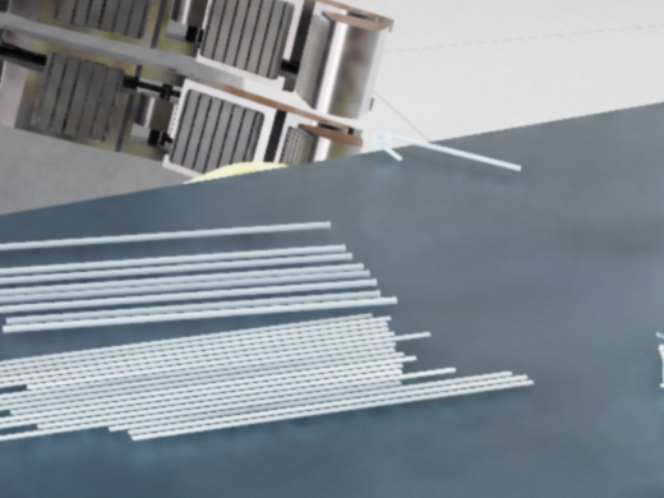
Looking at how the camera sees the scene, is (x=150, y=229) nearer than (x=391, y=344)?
No

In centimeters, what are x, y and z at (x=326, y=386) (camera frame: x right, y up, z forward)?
(-0.1, -2.4, 43.4)

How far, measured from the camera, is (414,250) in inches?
19.57

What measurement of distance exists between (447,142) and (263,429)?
148 mm

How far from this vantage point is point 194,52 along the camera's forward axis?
0.677 m

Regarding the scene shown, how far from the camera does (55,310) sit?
46.7 cm

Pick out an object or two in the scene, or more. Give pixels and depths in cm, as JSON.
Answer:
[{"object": "thin white rods", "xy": [110, 314], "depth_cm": 46.3}]

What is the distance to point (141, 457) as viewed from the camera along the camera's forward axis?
41.3 centimetres

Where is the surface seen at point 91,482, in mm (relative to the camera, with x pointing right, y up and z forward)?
(-39, -38, 405)

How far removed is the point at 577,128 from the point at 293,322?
0.126 meters

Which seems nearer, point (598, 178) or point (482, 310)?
point (482, 310)

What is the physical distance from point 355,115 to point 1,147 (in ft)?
0.716

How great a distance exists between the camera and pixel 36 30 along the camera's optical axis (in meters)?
0.798

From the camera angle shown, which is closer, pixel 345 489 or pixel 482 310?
pixel 345 489

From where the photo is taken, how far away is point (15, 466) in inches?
16.11

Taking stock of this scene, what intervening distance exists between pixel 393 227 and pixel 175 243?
0.045m

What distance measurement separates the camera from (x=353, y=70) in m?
0.617

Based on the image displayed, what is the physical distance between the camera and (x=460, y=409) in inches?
16.99
